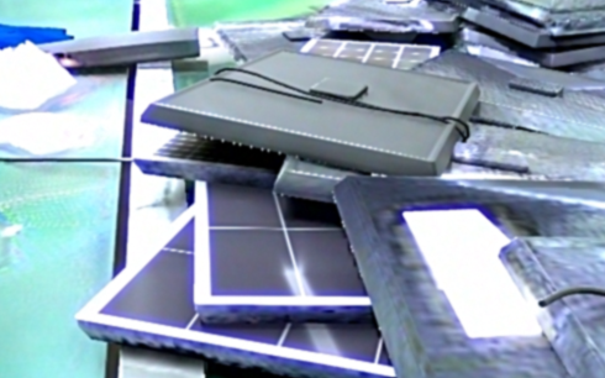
[INFO] depth of point (252, 288): 12 inches
[INFO] distance the panel at (122, 309) to point (101, 274): 3 inches
[INFO] the panel at (122, 309) depth value: 12 inches
[INFO] point (503, 148) z distance from camera: 18 inches
[INFO] point (503, 148) / point (230, 232) distance: 8 inches
